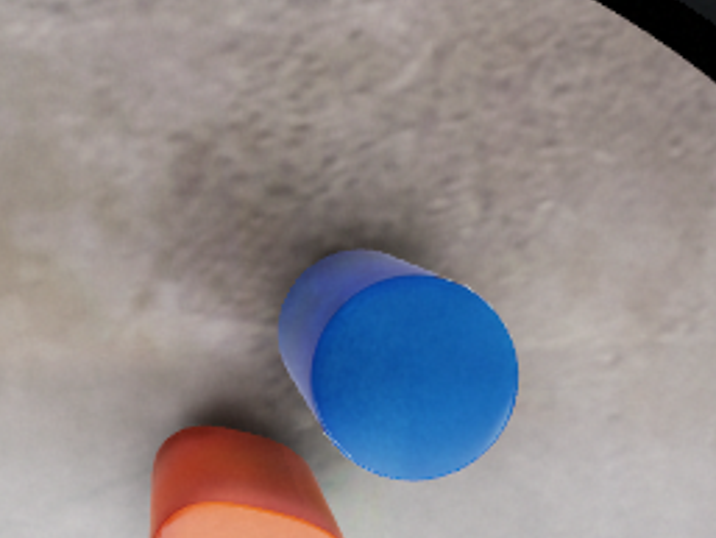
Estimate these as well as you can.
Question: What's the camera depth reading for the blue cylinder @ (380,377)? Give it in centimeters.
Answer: 12.5

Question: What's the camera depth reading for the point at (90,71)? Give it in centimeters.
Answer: 13.3

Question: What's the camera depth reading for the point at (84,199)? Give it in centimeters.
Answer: 13.7

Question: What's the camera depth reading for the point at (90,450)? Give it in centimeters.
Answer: 14.6

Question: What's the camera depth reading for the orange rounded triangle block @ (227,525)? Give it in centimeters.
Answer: 12.1

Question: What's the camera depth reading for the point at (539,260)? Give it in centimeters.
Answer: 16.9

